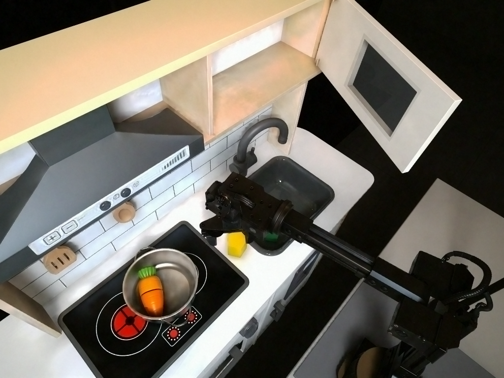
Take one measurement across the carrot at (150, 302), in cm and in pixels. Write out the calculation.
Actual size ≈ 3.3 cm
Endpoints: (142, 302), (163, 302)
Size in the image = 163 − 142 = 21 px
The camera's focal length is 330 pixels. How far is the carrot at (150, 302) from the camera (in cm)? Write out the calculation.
Depth = focal length × actual size ÷ size in the image = 330 × 3.3 ÷ 21 = 51.9 cm
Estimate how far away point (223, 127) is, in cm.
47.2
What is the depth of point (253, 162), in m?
0.750
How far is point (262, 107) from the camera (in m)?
0.510
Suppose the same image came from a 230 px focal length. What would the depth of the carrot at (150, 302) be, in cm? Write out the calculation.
Depth = focal length × actual size ÷ size in the image = 230 × 3.3 ÷ 21 = 36.1 cm
